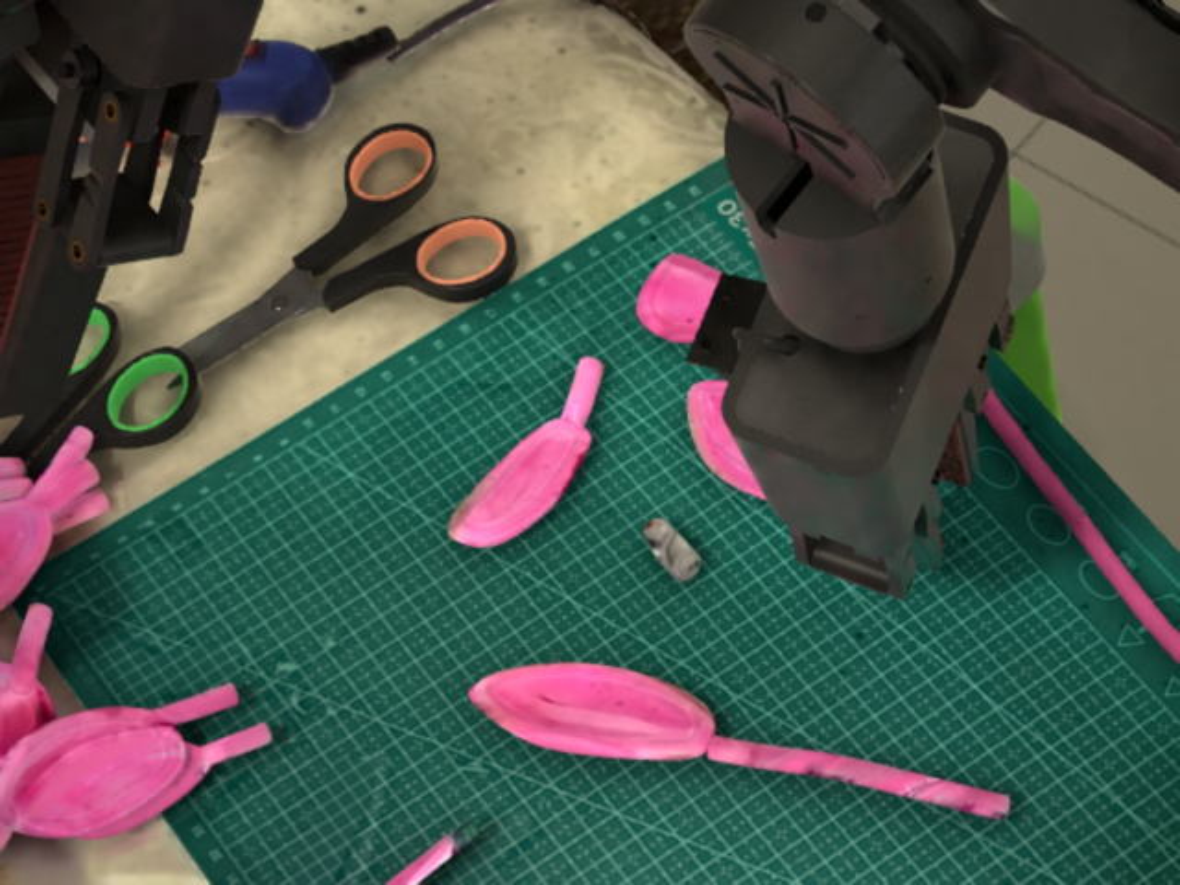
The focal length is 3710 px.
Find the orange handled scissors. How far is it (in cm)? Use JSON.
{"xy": [412, 251], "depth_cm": 121.3}
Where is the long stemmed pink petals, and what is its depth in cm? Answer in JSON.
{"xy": [467, 828], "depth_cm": 108.8}
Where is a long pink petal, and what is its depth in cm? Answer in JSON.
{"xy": [572, 716], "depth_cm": 111.4}
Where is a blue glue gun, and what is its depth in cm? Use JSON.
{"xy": [303, 82], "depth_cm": 124.1}
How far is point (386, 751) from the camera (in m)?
1.120
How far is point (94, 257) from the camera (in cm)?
102.8
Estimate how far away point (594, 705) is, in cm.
111.6
